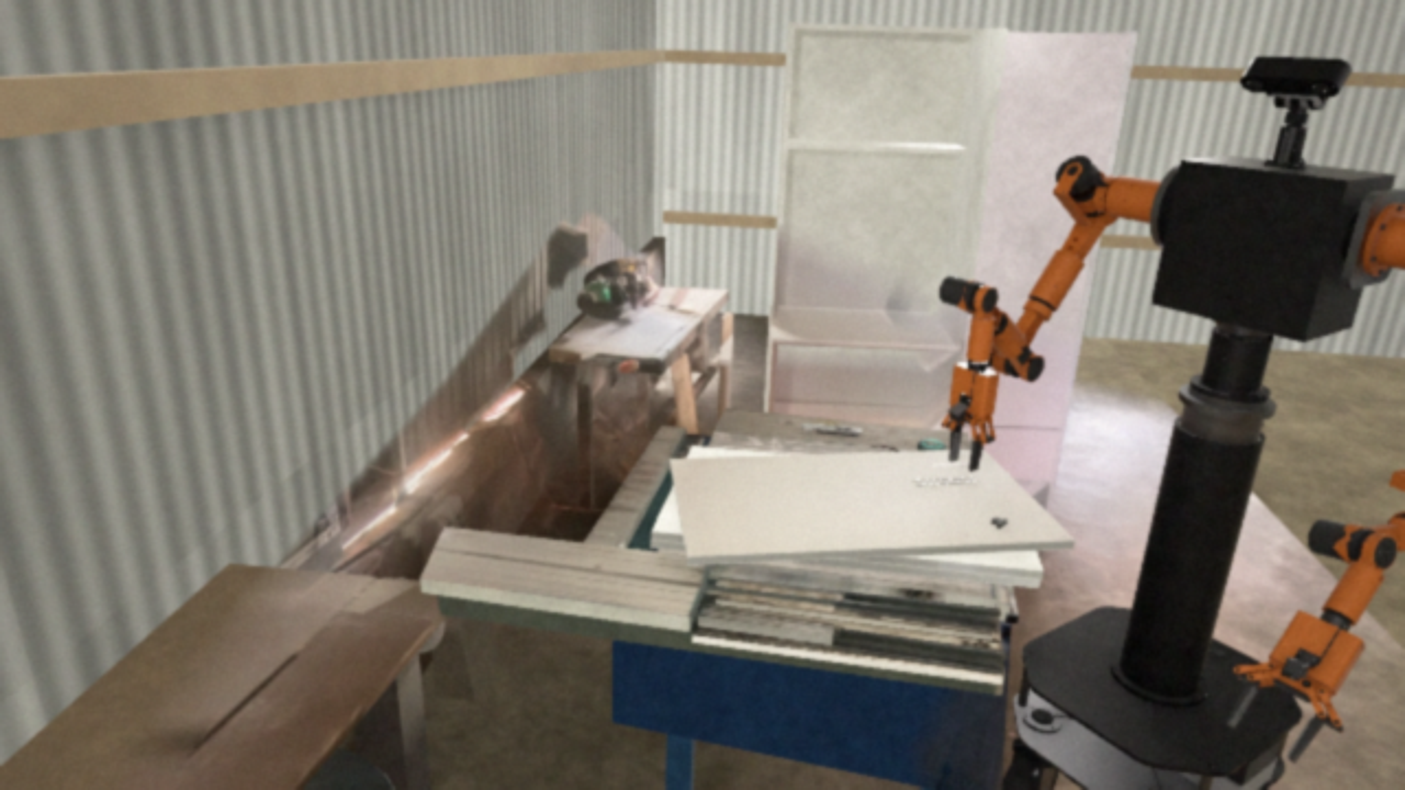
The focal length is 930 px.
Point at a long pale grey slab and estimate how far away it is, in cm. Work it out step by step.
Pixel: (624, 580)
Edge pixels: (430, 556), (702, 595)
Span in pixels = sqrt((702 - 430)**2 + (595 - 556)**2) = 275 px
Actual span ~ 49.5 cm
Distance = focal length * actual span / span in pixels = 930 * 49.5 / 275 = 167.4 cm
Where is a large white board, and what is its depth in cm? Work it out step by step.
Pixel: (789, 497)
Edge pixels: (678, 512), (1031, 497)
Span in pixels = sqrt((1031 - 678)**2 + (512 - 497)**2) = 353 px
Actual span ~ 71.1 cm
Distance = focal length * actual span / span in pixels = 930 * 71.1 / 353 = 187.3 cm
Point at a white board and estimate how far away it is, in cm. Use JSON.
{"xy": [995, 565], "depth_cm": 165.2}
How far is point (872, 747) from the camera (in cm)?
168.2
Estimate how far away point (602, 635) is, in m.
1.575
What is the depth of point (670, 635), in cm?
154.9
